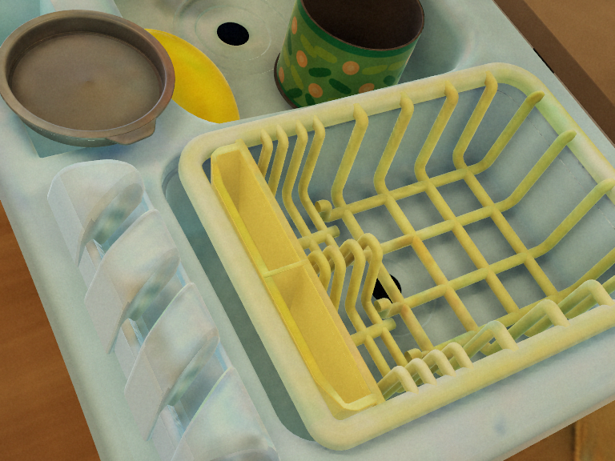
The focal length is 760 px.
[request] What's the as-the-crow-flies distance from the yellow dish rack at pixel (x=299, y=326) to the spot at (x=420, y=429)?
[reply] 0.066 m
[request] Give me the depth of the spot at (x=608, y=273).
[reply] 0.343 m
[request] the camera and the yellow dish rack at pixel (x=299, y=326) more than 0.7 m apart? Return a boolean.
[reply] false
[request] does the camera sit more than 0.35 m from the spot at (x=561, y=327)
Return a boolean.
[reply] false
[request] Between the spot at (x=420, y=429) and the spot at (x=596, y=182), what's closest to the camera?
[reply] the spot at (x=420, y=429)
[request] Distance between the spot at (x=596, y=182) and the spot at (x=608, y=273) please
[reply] 0.042 m
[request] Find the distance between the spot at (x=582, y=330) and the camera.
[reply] 0.282 m
